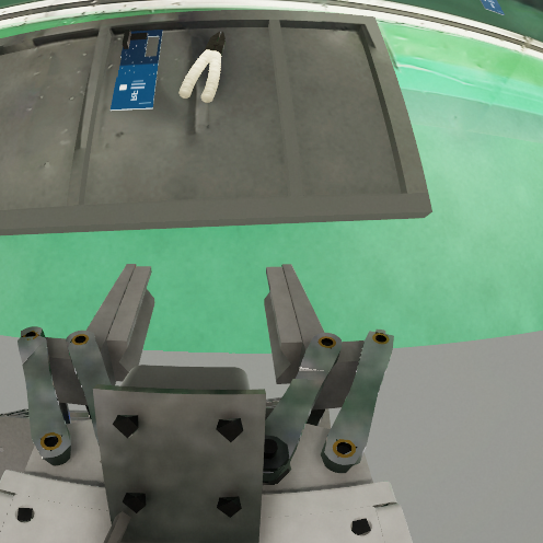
The dark grey tray at column 316, row 94 sits 0.31 m from the camera.
For the surface at column 187, row 381 versus the surface at column 206, row 19, closer to the camera is the surface at column 187, row 381.
The camera sees the metal rail at column 46, row 6 at a depth of 0.31 m.
The depth of the blue circuit board at column 127, row 88 is 0.29 m.
From where the picture was taken, the cutting pliers at column 184, row 91 is about 0.29 m away.
